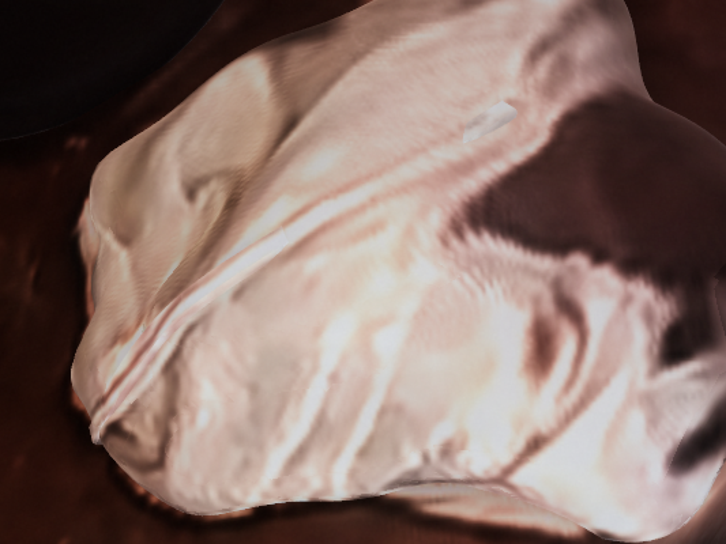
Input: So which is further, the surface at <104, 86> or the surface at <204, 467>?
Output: The surface at <104, 86>.
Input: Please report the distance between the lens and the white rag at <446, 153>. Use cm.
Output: 49.6 cm.
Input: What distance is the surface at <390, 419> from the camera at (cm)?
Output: 46.0 cm.
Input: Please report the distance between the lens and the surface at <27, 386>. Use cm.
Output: 50.7 cm.
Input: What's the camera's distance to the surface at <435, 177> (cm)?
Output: 48.6 cm.
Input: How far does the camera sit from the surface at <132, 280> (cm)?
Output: 49.7 cm.
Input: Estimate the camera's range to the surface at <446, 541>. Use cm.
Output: 45.4 cm.
